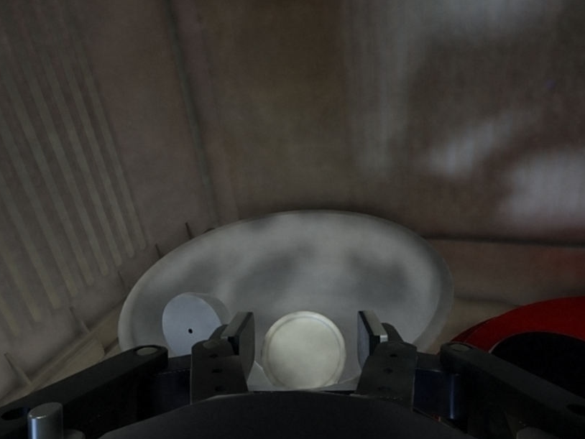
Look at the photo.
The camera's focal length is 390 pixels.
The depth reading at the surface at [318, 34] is 0.259 meters.
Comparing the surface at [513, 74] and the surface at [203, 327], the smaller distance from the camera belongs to the surface at [203, 327].
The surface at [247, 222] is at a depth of 0.301 meters.
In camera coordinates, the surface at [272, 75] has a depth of 0.282 meters.
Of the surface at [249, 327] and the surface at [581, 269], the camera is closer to the surface at [249, 327].
